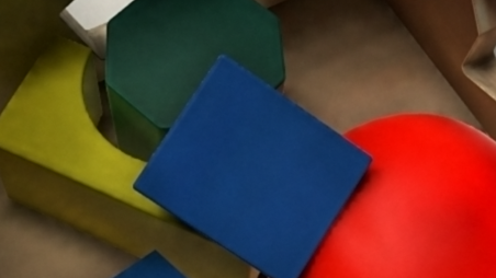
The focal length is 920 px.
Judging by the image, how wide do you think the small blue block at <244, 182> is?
1.4 in.
